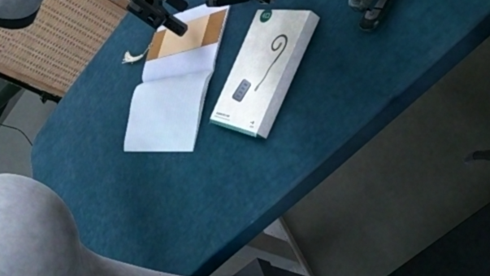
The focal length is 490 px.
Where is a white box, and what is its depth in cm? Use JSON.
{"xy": [249, 107], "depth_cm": 71.3}
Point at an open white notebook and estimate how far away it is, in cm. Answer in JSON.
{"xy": [188, 74], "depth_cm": 89.1}
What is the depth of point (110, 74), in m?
1.129
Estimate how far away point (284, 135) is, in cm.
67.7
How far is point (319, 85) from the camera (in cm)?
66.0
